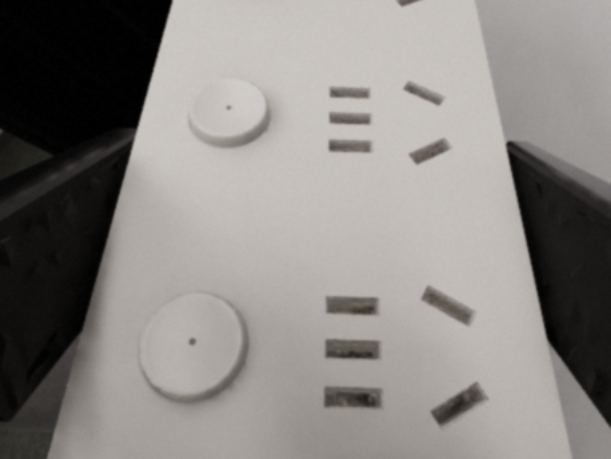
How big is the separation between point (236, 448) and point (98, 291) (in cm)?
3.0

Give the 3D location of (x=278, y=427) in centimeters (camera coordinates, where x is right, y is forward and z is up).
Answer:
(-0.4, 5.7, -2.6)

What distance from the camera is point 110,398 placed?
0.059 m

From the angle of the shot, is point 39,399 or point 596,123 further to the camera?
point 39,399

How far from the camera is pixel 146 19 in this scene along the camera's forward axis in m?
1.240

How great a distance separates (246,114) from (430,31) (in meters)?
0.044

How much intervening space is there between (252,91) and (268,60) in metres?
0.011

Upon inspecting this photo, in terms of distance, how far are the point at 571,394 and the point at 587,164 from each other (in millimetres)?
78

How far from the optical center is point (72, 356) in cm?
34.7

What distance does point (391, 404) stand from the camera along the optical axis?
5.8 cm

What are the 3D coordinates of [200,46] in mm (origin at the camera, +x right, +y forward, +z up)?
(-21, 89, 37)

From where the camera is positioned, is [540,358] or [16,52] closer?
[540,358]

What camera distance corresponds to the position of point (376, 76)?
0.280 ft

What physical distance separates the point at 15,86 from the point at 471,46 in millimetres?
1541

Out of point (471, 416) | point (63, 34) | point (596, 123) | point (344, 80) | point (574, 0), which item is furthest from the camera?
point (63, 34)

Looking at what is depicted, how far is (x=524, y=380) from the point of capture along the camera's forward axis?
60 mm

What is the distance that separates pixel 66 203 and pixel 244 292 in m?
0.027

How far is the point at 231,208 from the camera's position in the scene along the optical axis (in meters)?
0.072

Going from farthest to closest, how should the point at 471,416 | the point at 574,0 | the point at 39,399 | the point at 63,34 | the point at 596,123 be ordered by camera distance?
1. the point at 63,34
2. the point at 39,399
3. the point at 574,0
4. the point at 596,123
5. the point at 471,416

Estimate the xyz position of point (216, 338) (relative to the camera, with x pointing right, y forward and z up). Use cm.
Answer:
(-1.2, 6.1, -1.5)

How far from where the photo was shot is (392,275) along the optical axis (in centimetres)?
6.7

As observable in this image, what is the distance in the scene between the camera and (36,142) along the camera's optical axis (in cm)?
123.6

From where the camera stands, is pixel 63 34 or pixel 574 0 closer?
pixel 574 0
